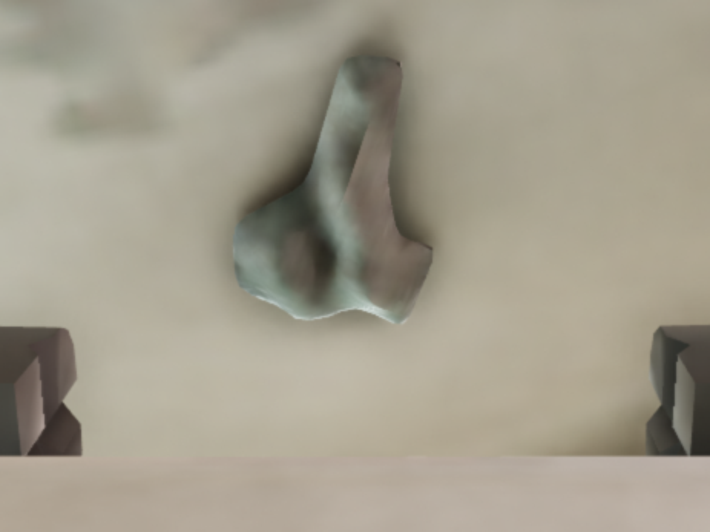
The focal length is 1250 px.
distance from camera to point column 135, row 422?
Around 15.3cm.

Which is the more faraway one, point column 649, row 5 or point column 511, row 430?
Point column 511, row 430.

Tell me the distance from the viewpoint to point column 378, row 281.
Around 13.5cm.

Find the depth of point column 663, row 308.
Around 14.4cm.

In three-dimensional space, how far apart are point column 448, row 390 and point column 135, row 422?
Around 3.8cm.

